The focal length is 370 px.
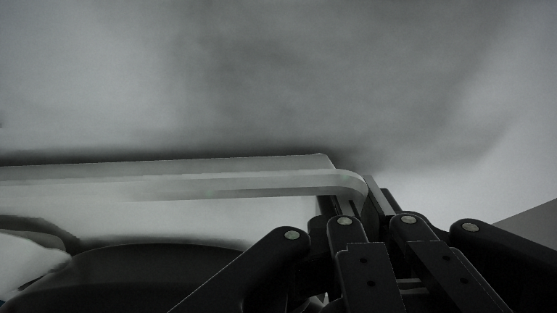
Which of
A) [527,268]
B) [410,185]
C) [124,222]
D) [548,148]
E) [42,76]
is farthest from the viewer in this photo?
[124,222]

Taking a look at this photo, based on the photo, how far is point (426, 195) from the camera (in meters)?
0.204

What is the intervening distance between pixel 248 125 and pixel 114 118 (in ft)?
0.170

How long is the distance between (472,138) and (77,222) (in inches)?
8.32

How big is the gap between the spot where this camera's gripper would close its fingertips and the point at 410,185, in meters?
0.042

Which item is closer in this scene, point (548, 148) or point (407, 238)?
point (407, 238)

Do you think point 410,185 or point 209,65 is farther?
point 410,185

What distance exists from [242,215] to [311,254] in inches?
3.77

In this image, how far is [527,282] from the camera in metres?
0.108

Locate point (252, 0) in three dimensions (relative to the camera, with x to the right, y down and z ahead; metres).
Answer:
(-0.007, -0.044, 0.105)

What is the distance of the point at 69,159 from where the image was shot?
0.169 metres

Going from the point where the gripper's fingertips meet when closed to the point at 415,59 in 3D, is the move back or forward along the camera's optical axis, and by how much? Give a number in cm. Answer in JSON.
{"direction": "back", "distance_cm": 5.0}

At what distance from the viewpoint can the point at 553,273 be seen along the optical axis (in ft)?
0.334

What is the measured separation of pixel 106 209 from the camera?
0.662ft

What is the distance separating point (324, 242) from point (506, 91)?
8.6 centimetres

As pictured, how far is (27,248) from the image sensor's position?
0.198 metres

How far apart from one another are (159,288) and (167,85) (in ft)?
0.391

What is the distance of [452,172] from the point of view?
18.4cm

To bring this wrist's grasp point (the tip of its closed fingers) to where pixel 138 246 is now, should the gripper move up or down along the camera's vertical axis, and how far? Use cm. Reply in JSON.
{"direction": "down", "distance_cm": 3.8}

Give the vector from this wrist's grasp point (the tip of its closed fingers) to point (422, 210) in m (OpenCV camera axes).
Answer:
(0.052, 0.013, 0.046)

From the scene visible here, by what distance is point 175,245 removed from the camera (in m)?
0.238

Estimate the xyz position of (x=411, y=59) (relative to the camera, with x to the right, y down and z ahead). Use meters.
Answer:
(0.044, -0.032, 0.124)

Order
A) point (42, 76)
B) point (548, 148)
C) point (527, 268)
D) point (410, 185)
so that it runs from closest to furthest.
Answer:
point (527, 268) → point (42, 76) → point (548, 148) → point (410, 185)

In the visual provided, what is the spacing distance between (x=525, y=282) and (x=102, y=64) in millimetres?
146

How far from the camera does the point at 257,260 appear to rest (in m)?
0.109

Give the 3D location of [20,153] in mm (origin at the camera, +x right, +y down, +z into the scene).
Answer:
(-113, -1, 165)
